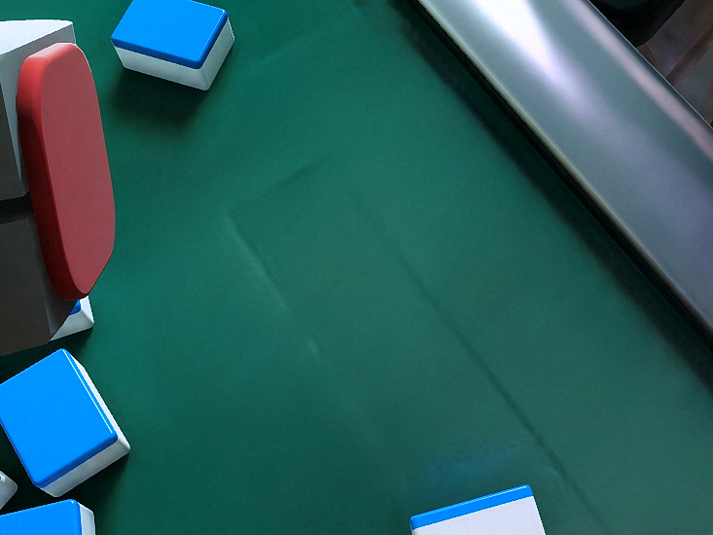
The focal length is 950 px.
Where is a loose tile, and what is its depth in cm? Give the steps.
Pixel: (52, 418)
Edge pixels: (25, 369), (88, 477)
Size in the image = √((88 - 25)² + (477 - 369)²) = 125 px
True size ≈ 4.9 cm
Distance = focal length × true size / size in the image = 950 × 4.9 / 125 = 37.2 cm
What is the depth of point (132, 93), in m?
0.459
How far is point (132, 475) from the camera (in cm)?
38.1
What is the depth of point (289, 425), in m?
0.390
